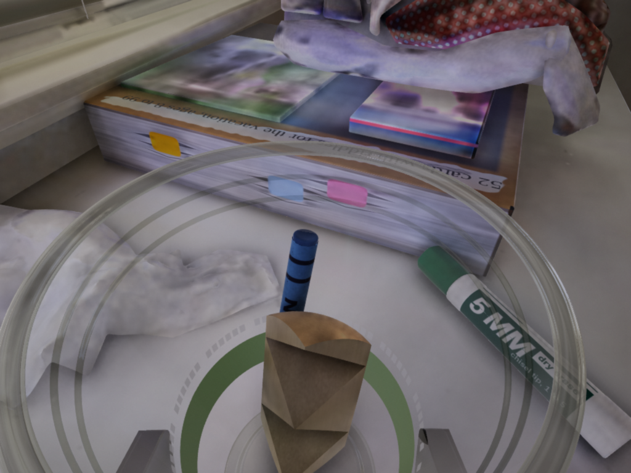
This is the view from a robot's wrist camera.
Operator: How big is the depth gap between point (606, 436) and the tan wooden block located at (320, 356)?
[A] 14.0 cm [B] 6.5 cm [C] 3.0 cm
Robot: C
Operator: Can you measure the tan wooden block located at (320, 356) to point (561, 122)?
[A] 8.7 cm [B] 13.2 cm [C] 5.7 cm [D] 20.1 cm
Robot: D
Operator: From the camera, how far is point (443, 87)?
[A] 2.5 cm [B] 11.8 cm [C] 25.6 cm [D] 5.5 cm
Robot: C
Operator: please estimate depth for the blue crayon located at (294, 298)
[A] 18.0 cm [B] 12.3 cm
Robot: B
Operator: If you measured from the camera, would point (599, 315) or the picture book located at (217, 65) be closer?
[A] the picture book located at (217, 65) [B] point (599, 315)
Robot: B
